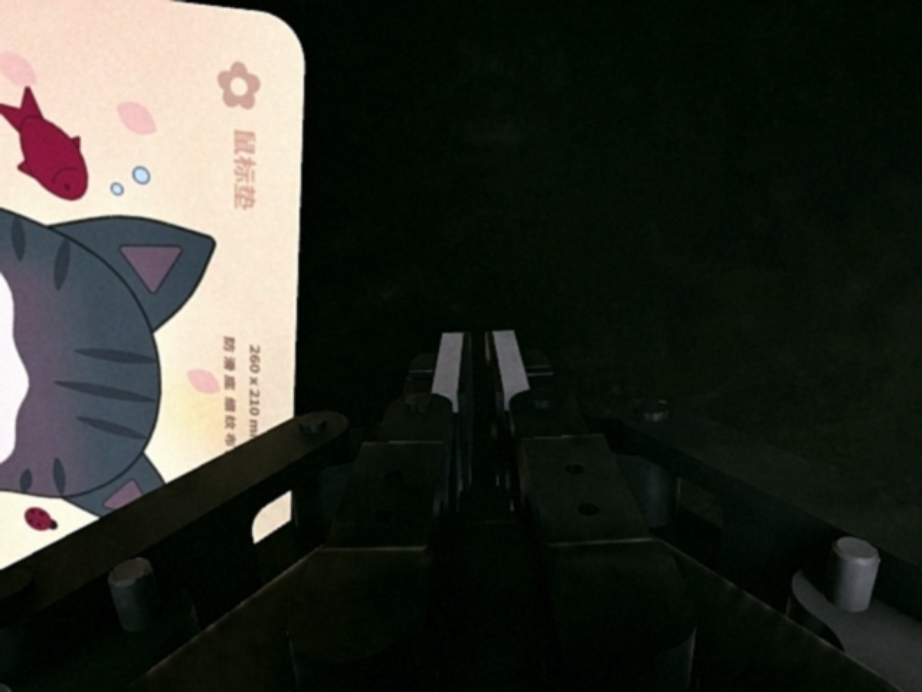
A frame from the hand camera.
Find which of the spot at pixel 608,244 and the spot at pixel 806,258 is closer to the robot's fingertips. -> The spot at pixel 608,244.
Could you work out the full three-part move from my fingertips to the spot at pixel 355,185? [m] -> 0.044 meters to the left / 0.033 meters up / 0.095 meters forward.
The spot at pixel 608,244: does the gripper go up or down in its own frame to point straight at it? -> Up.
